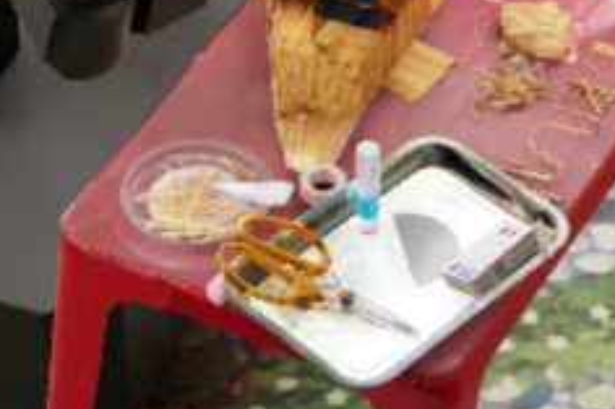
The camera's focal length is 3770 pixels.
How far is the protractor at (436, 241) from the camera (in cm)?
377.0
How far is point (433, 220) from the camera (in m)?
3.671
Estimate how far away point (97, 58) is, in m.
3.446
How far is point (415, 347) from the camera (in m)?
3.515
